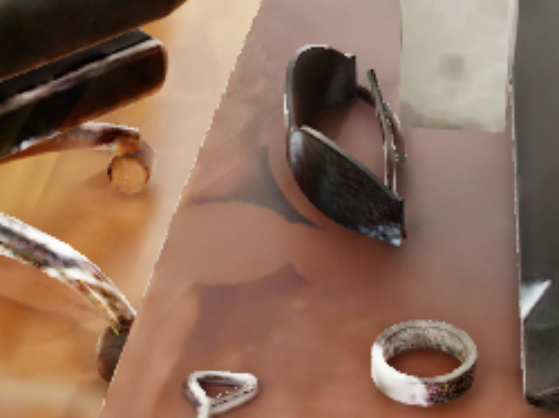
How far would I have to move to get from the dark sunglasses near (334, 79) to the shiny ring near (408, 390) in a straight line? I need it in centimeters.
~24.8 cm.
Check whether the shiny ring near (408, 390) measures more than 3 cm from side to side.
Yep.
Checking: how far is the metal wire key near (244, 376) from my camera right now? I need it in centimeters.
~97.9 cm.
depth from camera for the shiny ring near (408, 390)
I need it in centimeters.
~96.5 cm.
